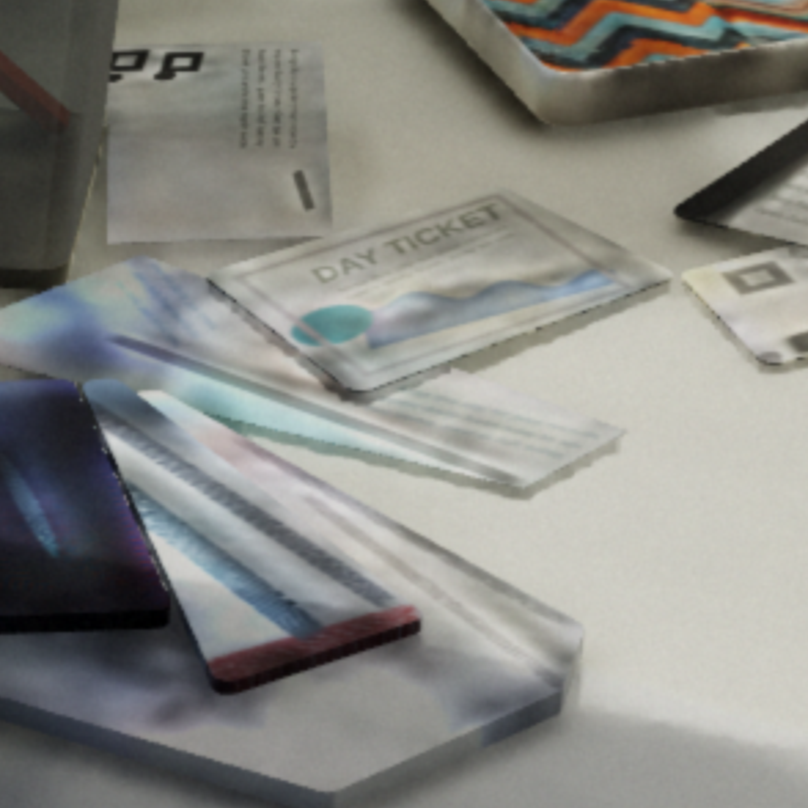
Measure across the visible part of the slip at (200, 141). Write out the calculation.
True span ≈ 4.7 cm
Endpoints: (107, 144), (326, 139)
Span in the image = √((326 - 107)² + (144 - 139)²) = 219 px
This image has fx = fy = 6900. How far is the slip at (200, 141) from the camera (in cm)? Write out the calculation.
Distance = focal length · true span / span in the image = 6900 · 4.7 / 219 = 148.1 cm
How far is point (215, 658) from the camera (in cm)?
126.3
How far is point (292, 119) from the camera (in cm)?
146.9
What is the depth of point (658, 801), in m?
1.243
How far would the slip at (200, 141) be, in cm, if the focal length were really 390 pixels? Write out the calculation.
Distance = focal length · true span / span in the image = 390 · 4.7 / 219 = 8.4 cm
